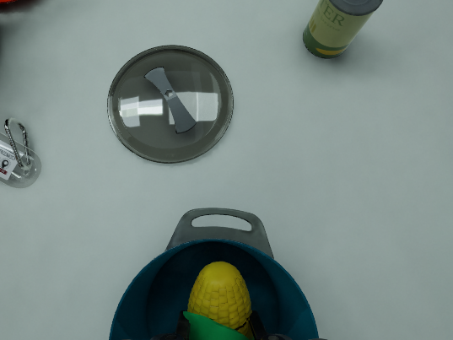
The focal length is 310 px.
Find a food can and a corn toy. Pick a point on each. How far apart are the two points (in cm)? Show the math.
Food can: at (332, 20), depth ≈ 24.5 cm
Corn toy: at (229, 301), depth ≈ 16.2 cm
Offset across the image ≈ 20.4 cm
Depth offset = 24.5 − 16.2 = 8.3 cm
Distance = √(offset across the image² + depth offset²) = √(20.4² + 8.3²) = 22.0 cm
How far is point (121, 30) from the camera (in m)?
0.298
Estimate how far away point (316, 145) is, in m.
0.273
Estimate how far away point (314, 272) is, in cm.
25.1
